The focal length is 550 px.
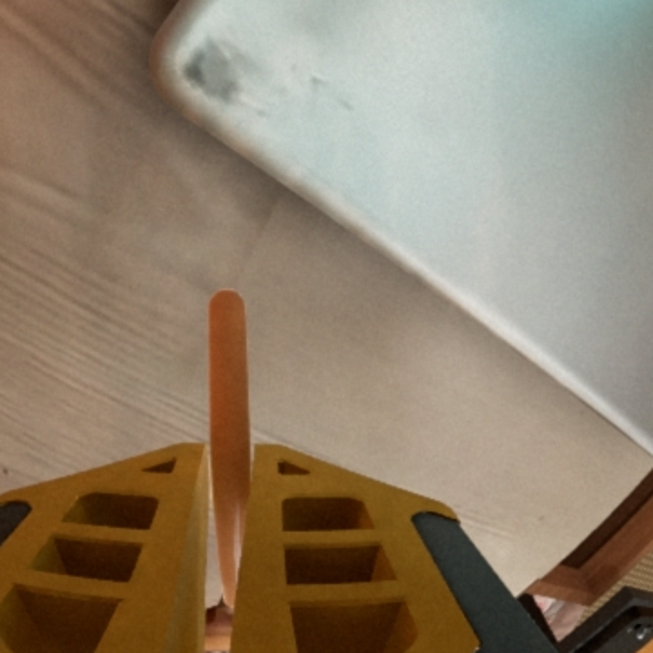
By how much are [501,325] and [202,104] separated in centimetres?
9.7

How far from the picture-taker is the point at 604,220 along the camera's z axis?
0.459 ft

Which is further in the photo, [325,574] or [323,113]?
[323,113]

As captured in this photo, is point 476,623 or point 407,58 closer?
point 476,623

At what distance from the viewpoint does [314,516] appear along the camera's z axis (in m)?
0.07

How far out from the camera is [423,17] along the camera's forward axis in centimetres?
10.7

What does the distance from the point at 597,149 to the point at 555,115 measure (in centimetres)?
1.7

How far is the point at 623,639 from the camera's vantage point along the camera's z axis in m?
0.29

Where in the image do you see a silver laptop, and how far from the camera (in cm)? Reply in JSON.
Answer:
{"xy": [543, 4], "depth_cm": 11.0}

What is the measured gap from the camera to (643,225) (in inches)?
5.66

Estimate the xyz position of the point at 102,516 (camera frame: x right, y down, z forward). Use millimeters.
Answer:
(-30, 27, 69)

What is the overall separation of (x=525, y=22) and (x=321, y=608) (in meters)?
0.12

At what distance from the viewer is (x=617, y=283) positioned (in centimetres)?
15.1

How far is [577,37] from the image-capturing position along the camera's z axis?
0.12 m

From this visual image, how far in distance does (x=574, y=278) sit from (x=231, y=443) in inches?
4.29

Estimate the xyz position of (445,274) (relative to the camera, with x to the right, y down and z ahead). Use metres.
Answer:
(0.030, -0.012, 0.137)

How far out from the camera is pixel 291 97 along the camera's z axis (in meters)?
0.11
